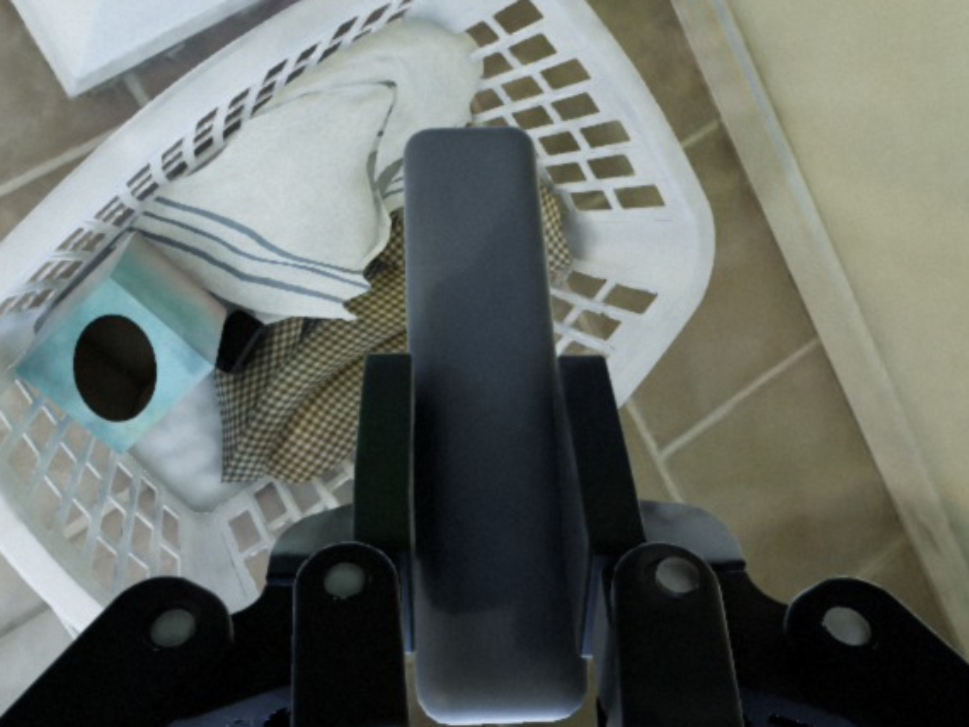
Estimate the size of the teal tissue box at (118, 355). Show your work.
Actual span ≈ 16.0 cm
Endpoints: (67, 413), (188, 277)
Span in pixels = √((188 − 67)² + (413 − 277)²) = 182 px
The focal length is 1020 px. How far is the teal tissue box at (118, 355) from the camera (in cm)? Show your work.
Distance from the camera = focal length × actual span ÷ span in pixels = 1020 × 16.0 ÷ 182 = 89.7 cm
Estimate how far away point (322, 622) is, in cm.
10.7
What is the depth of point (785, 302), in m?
1.226
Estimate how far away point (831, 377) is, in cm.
125.7
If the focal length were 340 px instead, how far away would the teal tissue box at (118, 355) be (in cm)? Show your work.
Distance from the camera = focal length × actual span ÷ span in pixels = 340 × 16.0 ÷ 182 = 29.9 cm
